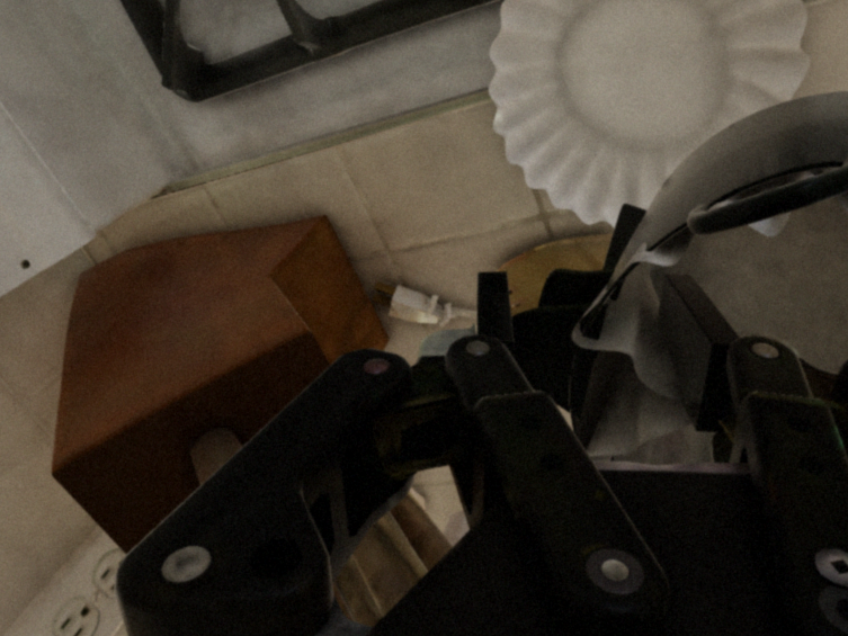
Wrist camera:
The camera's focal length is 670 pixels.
**Question:** Checking: how far is the white power cord from my camera right now? (in cm) Just the number.
**Answer:** 45.9

**Question:** Would you need to slide right to line up with the white power cord? (yes/no)
**Answer:** no

**Question:** How far does the TCP still need to travel forward to reach the level of the grate at [188, 82]? (in cm) Just the number.
**Answer:** 28.8

**Question:** Is the grate at [188, 82] to your left, gripper-wise? (yes/no)
**Answer:** yes

**Question:** Fingertips: closer than 10 cm to pixel [800, 324]? (yes/no)
**Answer:** yes

**Question:** Operator here: in the gripper camera, should I jog up or down to aim at the grate at [188, 82]?
**Answer:** up

**Question:** How far would the fingers have to move in a straight line to touch pixel [125, 499]? (in cm) Just the number.
**Answer:** 23.2

